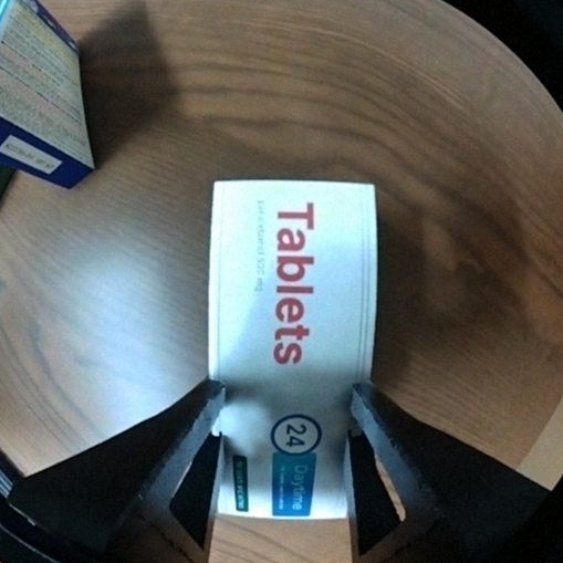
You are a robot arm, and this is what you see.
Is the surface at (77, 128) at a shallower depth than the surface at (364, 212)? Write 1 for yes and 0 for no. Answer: 0
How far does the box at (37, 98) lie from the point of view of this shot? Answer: ~9.2 cm
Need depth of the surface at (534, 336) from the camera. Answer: ~14.7 cm
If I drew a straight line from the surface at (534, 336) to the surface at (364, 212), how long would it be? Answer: ~18.8 cm
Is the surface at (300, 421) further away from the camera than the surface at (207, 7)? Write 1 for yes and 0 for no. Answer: 0
